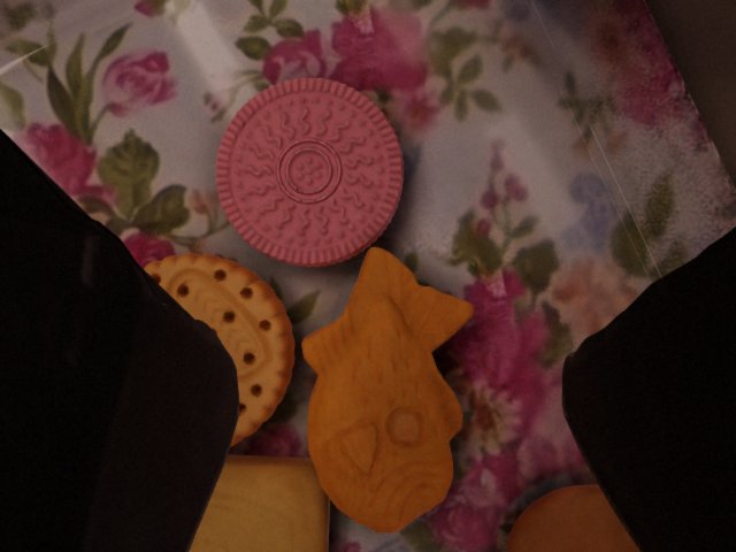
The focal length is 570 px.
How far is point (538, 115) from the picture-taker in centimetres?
14.5

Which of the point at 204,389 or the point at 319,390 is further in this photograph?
the point at 319,390

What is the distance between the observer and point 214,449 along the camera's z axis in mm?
79

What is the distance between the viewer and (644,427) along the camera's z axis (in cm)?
6.6

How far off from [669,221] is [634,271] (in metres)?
0.015

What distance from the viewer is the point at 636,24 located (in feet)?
0.430

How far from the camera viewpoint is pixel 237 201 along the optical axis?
0.450 ft

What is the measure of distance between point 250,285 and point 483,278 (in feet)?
0.191

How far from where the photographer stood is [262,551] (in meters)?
0.136

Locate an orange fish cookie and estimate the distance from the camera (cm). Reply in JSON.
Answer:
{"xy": [390, 390], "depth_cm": 12.5}

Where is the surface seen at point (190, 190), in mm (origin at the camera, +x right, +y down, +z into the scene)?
(-46, -22, 147)

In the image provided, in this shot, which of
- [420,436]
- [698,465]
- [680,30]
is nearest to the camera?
[698,465]

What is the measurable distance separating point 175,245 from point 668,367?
120mm

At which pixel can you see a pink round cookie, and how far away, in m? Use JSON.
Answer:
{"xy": [303, 147], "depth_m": 0.137}

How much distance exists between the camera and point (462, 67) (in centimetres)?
14.5

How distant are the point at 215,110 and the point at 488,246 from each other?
7.8cm

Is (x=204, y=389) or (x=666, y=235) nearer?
(x=204, y=389)

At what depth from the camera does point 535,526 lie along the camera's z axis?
13.3 cm

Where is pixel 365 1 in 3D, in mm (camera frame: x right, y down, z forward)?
(-1, -71, 146)
